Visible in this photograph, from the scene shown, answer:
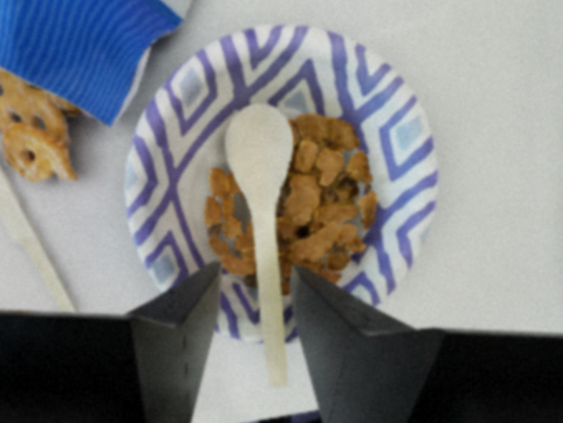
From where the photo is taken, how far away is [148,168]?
0.124 m

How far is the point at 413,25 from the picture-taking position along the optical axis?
0.177 meters

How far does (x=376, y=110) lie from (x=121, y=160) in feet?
0.463

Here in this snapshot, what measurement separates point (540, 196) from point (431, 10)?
12.6 cm

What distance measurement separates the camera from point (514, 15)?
7.29 inches

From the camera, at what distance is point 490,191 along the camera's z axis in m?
0.191

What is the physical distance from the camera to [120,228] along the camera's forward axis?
0.157 metres

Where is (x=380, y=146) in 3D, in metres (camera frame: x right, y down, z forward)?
(0.046, -0.030, 0.154)

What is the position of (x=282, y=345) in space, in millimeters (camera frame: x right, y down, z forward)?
(-2, 70, 131)

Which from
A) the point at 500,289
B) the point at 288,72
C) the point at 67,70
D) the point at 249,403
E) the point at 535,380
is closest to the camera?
the point at 535,380

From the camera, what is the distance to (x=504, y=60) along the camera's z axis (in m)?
0.186

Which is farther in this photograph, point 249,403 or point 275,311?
point 249,403

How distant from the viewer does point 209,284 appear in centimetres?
7.8

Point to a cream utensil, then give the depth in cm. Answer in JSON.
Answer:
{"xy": [267, 146], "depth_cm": 15.5}

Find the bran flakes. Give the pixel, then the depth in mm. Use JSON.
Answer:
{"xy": [325, 214], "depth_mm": 159}

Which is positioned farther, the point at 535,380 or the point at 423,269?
the point at 423,269

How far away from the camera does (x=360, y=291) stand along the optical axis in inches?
5.72

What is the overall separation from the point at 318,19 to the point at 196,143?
0.309ft
